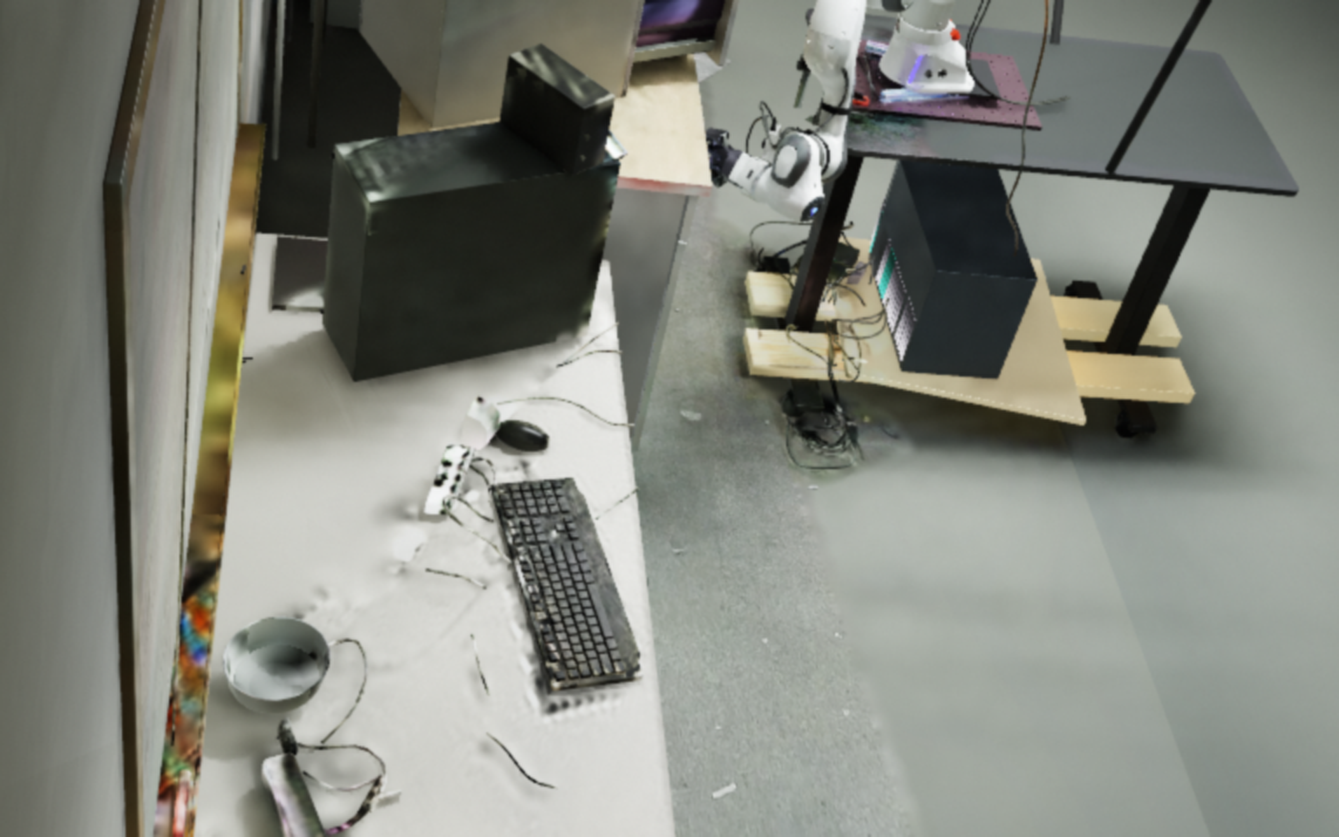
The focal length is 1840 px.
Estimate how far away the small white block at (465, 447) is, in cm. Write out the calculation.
Physical size: about 22.3 cm
Edges: (429, 513), (492, 402)
Size in pixels = sqrt((492 - 429)^2 + (513 - 402)^2) = 128 px
Depth = focal length * physical size / size in pixels = 1840 * 22.3 / 128 = 320.6 cm
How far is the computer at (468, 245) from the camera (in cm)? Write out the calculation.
Physical size: about 52.6 cm
Edges: (326, 265), (608, 226)
Size in pixels = sqrt((608 - 326)^2 + (265 - 226)^2) = 285 px
Depth = focal length * physical size / size in pixels = 1840 * 52.6 / 285 = 339.6 cm
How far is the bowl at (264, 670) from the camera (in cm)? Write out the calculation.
Physical size: about 16.2 cm
Edges: (223, 665), (329, 665)
Size in pixels = 329 - 223 = 106 px
Depth = focal length * physical size / size in pixels = 1840 * 16.2 / 106 = 281.2 cm
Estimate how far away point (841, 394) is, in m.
4.75
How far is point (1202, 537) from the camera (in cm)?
459.8
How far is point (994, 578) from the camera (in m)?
4.36
